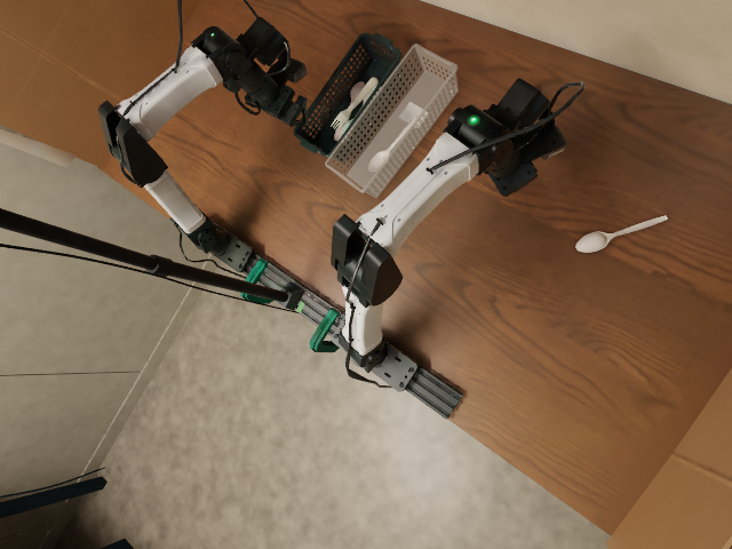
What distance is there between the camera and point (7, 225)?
21.70 inches

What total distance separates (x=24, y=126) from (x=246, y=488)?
4.887ft

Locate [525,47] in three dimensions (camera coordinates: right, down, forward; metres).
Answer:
(0.354, -0.504, 1.087)

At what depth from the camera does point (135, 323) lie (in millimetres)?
1980

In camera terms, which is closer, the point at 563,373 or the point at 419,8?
the point at 563,373

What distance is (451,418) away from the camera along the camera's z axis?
1.015 m

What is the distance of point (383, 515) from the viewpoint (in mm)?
1762

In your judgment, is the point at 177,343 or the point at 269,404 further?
the point at 177,343

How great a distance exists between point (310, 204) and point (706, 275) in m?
0.845

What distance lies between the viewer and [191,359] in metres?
2.170

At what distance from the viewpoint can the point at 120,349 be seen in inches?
78.27

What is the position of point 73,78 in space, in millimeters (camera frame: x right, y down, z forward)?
(-778, -522, 1302)

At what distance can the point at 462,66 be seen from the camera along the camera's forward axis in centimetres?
113.3

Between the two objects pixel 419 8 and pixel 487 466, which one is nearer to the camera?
pixel 419 8

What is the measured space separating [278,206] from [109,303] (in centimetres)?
97.0

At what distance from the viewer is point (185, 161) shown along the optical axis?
1.388 meters

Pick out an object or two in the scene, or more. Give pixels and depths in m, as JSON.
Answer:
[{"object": "clear plastic basket", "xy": [427, 106], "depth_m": 1.047}, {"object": "dark plastic basket", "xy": [375, 70], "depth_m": 1.208}, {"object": "white plastic spoon", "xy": [598, 241], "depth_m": 0.955}, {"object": "off-white fork", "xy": [343, 114], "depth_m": 1.197}]

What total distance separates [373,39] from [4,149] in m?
1.001
